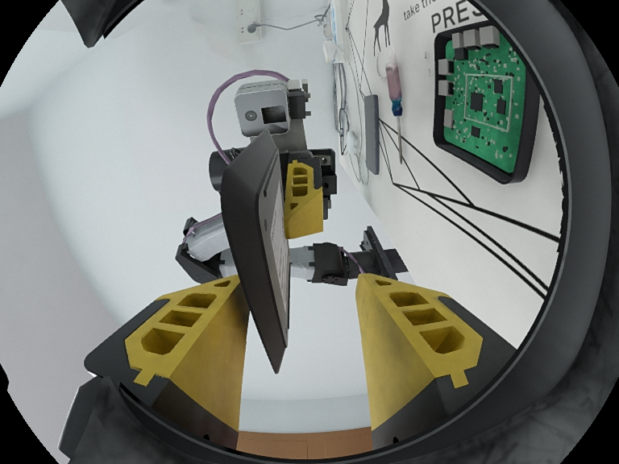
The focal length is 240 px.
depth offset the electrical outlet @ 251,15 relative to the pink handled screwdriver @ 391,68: 350 mm
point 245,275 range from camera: 69 mm
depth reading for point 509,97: 93 mm
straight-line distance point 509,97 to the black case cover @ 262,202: 162 mm
